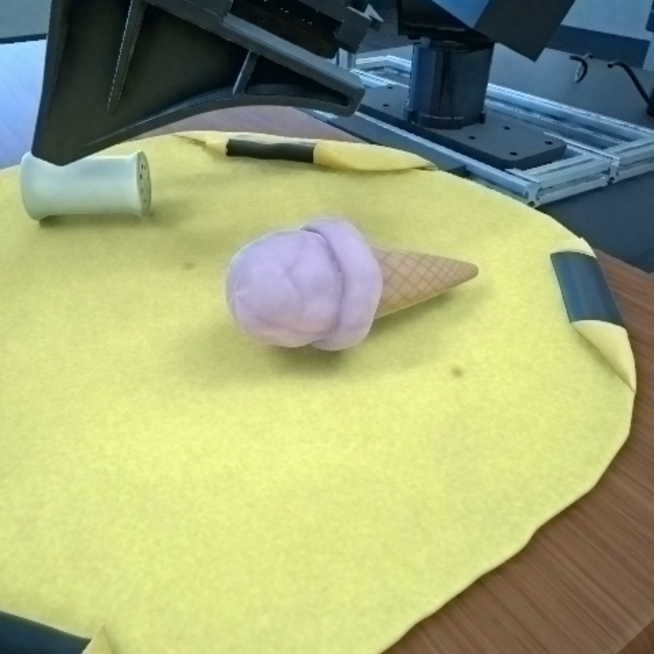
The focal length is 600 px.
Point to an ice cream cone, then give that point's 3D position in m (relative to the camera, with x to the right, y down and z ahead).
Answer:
[324, 266], at (-0.001, -0.017, 0.170)

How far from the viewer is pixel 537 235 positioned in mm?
264

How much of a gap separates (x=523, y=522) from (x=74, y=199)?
0.210 m

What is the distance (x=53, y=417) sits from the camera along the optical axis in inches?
6.64

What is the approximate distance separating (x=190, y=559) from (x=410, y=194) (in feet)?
0.684

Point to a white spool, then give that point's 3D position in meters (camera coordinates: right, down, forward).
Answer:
[36,181], at (-0.123, -0.061, 0.245)

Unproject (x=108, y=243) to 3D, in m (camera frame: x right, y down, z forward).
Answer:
(-0.092, -0.035, 0.248)

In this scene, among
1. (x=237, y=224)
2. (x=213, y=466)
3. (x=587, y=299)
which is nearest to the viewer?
(x=213, y=466)

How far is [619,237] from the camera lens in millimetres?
405

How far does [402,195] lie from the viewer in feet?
0.961

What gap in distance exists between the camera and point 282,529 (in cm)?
14.4

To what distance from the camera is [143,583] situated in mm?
132

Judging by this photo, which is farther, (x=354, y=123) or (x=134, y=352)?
(x=354, y=123)

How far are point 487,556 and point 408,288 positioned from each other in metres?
0.084

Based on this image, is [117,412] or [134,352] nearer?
[117,412]

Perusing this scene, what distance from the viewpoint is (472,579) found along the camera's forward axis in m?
0.136

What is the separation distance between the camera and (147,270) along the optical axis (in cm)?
23.2

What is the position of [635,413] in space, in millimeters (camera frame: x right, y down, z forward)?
(89, 25, 183)

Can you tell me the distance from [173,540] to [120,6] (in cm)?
16.3
